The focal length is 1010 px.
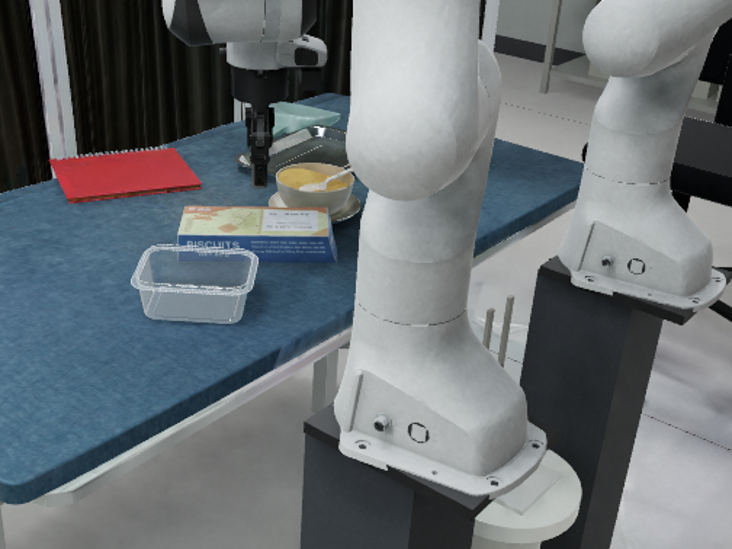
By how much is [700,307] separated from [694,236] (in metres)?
0.095

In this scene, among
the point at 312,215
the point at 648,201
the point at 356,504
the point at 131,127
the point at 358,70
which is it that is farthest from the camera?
the point at 131,127

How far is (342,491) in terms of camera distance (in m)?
1.059

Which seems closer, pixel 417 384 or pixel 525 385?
pixel 417 384

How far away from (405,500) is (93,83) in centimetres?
107.7

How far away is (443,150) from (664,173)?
24.16 inches

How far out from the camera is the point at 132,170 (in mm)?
1624

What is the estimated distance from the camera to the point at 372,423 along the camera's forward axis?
100.2cm

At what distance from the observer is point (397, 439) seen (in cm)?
99.5

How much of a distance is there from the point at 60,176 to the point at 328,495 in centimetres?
78.3

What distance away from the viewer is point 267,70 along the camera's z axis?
4.285 feet

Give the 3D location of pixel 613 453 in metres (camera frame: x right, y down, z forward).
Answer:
(0.365, 0.266, 1.516)

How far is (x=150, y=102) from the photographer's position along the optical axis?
6.229 feet

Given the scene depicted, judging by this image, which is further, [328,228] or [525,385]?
[525,385]

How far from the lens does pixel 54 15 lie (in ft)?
5.387

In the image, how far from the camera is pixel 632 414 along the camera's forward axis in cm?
152.6

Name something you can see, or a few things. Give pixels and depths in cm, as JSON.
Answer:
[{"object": "red spiral notebook", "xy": [161, 164], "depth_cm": 165.5}, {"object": "off-white bowl", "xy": [307, 198], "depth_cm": 147.0}, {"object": "clear plastic container", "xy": [159, 276], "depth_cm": 129.2}]

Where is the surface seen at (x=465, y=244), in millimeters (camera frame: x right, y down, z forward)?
(91, -27, 942)
